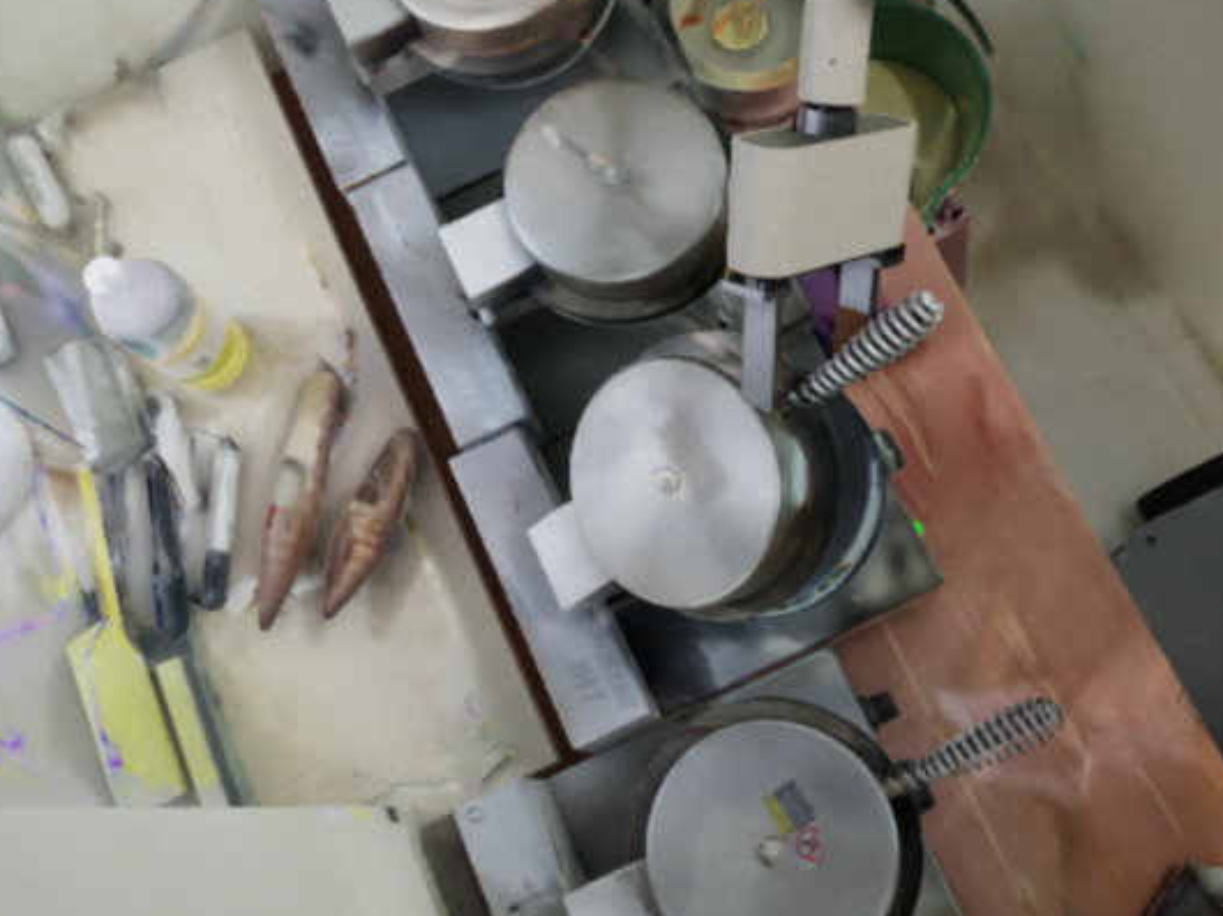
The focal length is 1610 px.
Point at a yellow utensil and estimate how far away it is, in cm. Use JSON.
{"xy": [134, 751], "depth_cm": 131.3}
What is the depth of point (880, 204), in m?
1.051
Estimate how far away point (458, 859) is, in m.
1.380
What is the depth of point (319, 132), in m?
1.410
